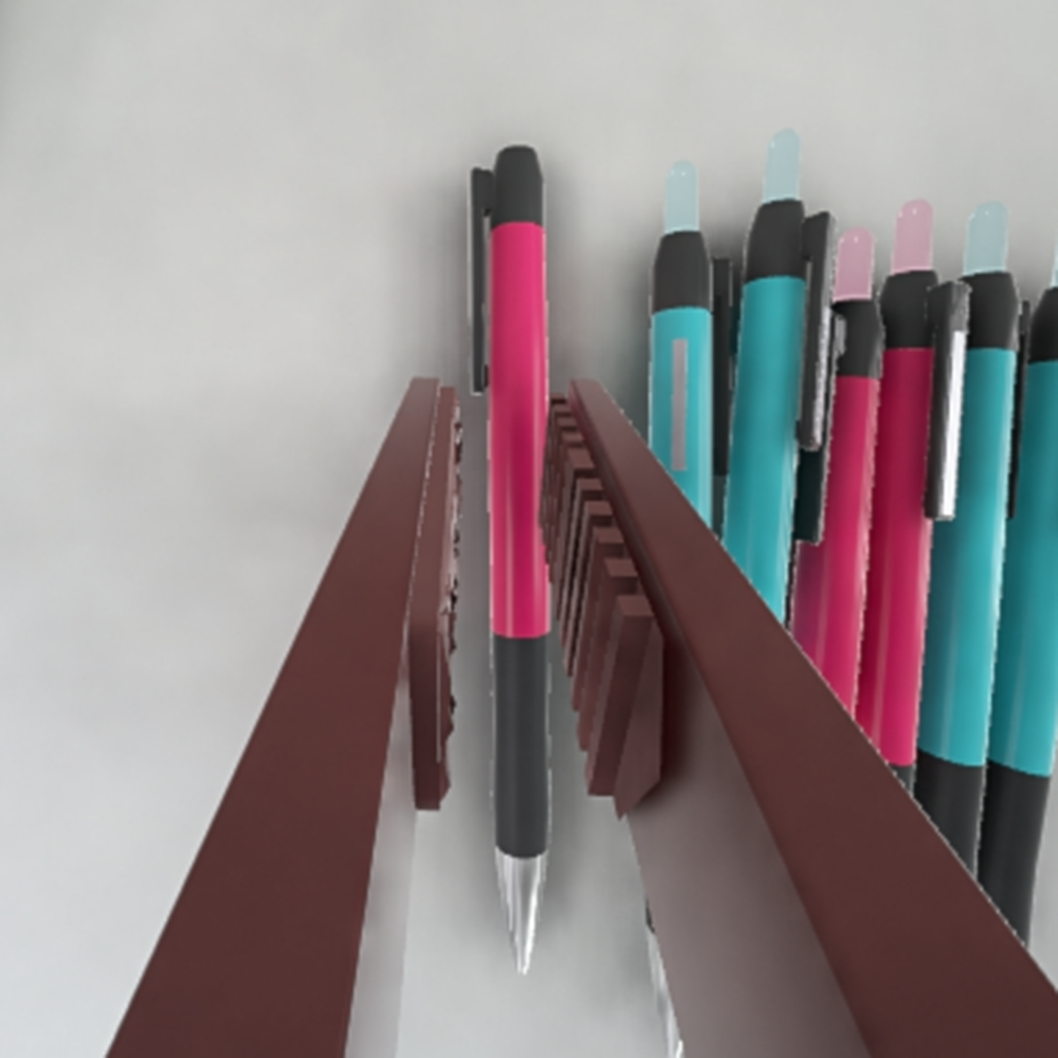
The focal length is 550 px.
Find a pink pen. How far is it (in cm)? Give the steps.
Pixel: (922, 446)
Edges: (897, 765), (928, 203)
Size in pixels = √((928 - 897)² + (765 - 203)²) = 563 px
True size ≈ 9.1 cm
Depth = focal length × true size / size in pixels = 550 × 9.1 / 563 = 8.9 cm
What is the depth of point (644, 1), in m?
0.099
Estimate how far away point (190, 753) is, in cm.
9.8
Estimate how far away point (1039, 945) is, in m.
0.097
